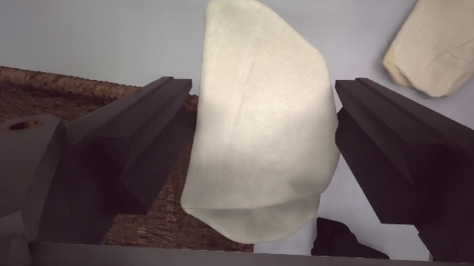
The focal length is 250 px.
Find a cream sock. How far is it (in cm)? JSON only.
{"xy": [270, 154], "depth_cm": 9.6}
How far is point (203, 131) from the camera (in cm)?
10.0
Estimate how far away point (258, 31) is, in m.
0.10
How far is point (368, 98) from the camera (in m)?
0.08
